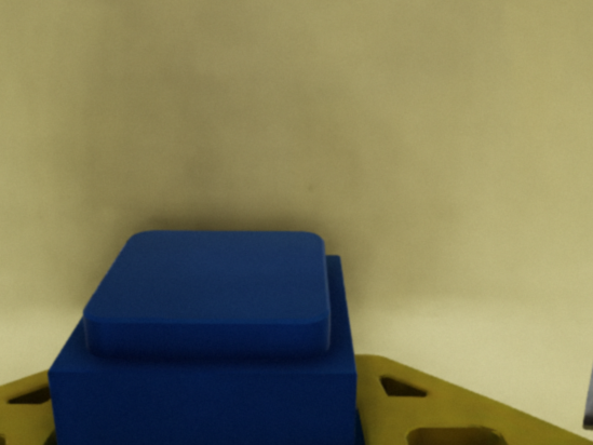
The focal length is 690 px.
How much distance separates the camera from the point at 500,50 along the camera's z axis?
10.5 cm

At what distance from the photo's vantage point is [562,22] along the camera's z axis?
0.103 metres

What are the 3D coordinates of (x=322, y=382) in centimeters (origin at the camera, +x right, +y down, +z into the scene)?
(0.3, 1.6, 7.0)

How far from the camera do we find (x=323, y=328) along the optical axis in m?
0.072

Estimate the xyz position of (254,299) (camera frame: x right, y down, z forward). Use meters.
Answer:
(-0.005, 0.008, 0.075)

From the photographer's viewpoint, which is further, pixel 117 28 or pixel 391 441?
pixel 117 28

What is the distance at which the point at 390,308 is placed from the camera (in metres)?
0.120

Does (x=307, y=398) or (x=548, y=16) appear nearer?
(x=307, y=398)

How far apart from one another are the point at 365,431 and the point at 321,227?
0.045 metres

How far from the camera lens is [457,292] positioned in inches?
4.68

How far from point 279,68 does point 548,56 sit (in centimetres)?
4.1

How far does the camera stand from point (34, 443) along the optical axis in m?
0.074

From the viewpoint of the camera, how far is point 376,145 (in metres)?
0.109

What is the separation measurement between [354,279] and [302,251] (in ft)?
0.102

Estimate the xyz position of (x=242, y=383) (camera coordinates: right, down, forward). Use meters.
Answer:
(-0.006, 0.017, 0.070)

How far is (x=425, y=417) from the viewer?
0.257 ft

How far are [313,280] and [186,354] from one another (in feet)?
0.057

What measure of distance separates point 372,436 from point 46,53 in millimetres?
73

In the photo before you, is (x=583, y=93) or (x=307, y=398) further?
(x=583, y=93)

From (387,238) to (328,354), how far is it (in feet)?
0.147

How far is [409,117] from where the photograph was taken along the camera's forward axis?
0.108 m
